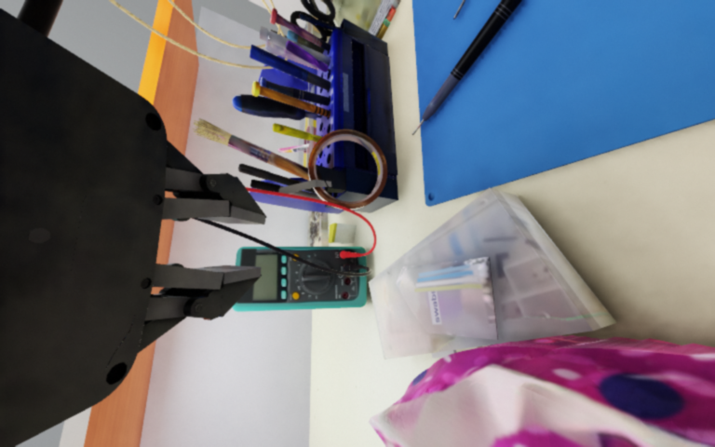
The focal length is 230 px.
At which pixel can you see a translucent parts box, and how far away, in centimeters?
(492, 225), 15.4 centimeters

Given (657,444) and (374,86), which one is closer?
(657,444)

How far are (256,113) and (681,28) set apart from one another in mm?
322

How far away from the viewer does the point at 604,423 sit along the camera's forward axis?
2.94 inches

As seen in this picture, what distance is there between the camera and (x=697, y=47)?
108 millimetres

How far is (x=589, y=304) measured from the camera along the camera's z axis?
0.12 meters

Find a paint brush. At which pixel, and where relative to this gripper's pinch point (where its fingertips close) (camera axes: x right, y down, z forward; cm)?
(262, 155), offset (-2.8, -9.0, 9.9)

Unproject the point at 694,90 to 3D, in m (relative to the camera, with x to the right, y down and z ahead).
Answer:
(0.156, -0.061, 0.108)

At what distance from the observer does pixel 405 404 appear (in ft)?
0.43

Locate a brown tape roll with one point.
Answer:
(336,135)

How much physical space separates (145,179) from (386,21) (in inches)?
16.34

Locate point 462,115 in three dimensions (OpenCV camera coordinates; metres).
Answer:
(0.099, -0.102, 0.220)

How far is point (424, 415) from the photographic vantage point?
0.12 metres

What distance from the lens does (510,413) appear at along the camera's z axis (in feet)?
0.28

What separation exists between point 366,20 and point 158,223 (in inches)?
18.41

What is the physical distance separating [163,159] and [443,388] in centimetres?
15.0

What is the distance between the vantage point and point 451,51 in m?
0.24

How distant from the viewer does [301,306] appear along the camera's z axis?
31.8 cm

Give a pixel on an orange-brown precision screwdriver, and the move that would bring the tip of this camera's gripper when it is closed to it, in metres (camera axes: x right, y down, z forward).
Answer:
(259, 89), offset (-0.023, -0.151, 0.080)

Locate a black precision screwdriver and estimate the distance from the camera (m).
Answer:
[471,52], 0.205 m

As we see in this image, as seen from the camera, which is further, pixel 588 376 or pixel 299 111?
pixel 299 111

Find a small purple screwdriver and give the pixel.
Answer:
(319,65)

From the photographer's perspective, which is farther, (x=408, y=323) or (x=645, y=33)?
(x=408, y=323)
